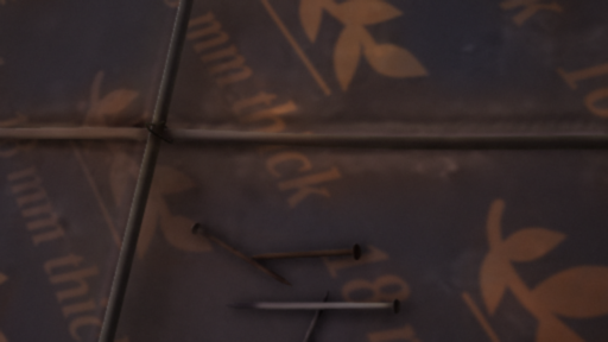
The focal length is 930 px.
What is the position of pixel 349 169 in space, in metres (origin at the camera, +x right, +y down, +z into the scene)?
(0.028, -0.001, 0.581)

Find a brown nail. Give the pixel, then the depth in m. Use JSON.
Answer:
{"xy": [342, 252], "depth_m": 0.558}

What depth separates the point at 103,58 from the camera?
27.81 inches

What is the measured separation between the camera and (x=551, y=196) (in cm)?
52.0

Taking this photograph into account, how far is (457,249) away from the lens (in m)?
0.534

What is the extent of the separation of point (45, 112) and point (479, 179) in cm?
35.1

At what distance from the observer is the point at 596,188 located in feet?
1.673

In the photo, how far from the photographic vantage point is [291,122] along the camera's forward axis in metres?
0.611

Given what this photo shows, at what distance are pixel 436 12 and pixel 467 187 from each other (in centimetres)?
11.9

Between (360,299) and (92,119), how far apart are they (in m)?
0.263

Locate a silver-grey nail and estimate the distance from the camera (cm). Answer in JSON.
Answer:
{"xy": [311, 305], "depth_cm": 55.5}

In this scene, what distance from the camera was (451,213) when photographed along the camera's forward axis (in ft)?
1.779

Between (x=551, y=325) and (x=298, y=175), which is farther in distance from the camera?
(x=298, y=175)

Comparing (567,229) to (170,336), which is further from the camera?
(170,336)

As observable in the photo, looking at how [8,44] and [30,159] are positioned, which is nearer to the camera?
[30,159]

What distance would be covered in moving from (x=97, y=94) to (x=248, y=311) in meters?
0.221

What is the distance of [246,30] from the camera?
0.652 metres

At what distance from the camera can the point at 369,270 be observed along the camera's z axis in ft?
1.817

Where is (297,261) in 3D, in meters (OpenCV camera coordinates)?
(-0.004, 0.056, 0.577)
